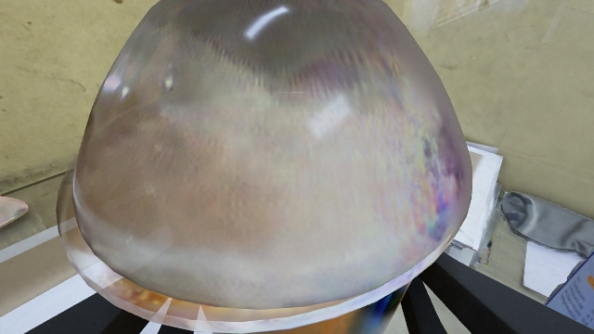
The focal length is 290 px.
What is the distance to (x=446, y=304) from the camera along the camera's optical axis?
0.077 metres

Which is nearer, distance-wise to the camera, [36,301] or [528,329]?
[528,329]

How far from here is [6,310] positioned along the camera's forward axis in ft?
0.865

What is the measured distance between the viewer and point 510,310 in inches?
2.39

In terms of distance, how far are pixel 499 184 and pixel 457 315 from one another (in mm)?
428

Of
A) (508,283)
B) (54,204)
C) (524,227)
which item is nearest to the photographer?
(508,283)

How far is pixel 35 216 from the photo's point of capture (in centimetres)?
36.7

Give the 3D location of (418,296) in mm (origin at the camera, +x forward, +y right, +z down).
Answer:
(100, 41, 44)

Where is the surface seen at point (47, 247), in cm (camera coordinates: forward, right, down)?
(32.3, -27.6, 8.9)

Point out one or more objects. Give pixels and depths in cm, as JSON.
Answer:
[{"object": "grey sock", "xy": [534, 225], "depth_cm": 35.8}, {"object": "clear domed cup lid", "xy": [235, 227], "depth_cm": 3.6}, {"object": "flat rectangular panel", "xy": [476, 238], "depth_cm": 28.6}]

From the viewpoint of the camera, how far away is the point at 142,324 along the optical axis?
7.0 centimetres

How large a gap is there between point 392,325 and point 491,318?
0.774ft

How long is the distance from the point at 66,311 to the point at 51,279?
0.311m

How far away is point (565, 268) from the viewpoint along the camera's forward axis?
317 mm

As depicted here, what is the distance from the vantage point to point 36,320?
10.01 inches

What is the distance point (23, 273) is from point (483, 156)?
56.4 cm

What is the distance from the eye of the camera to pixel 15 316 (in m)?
0.257

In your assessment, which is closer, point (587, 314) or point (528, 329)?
point (528, 329)
